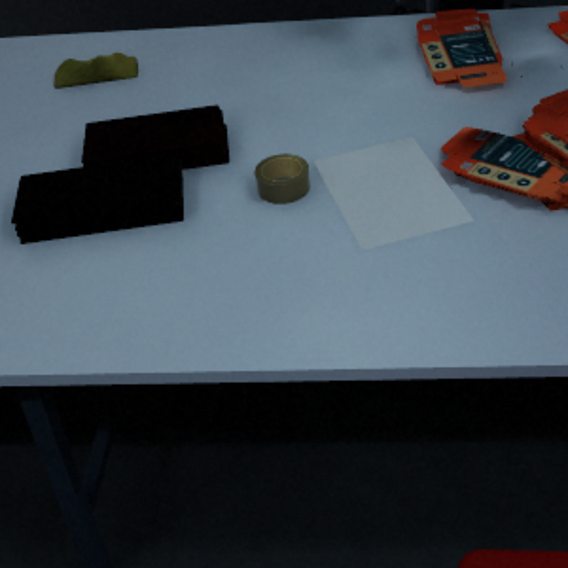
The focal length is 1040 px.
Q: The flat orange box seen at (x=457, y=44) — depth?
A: It's about 2.33 m away.
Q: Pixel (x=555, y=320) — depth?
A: It's about 1.66 m away.
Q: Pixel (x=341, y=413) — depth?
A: It's about 2.50 m away.
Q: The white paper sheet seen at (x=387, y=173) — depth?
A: It's about 2.01 m away.
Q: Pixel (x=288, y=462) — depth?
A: It's about 2.40 m away.
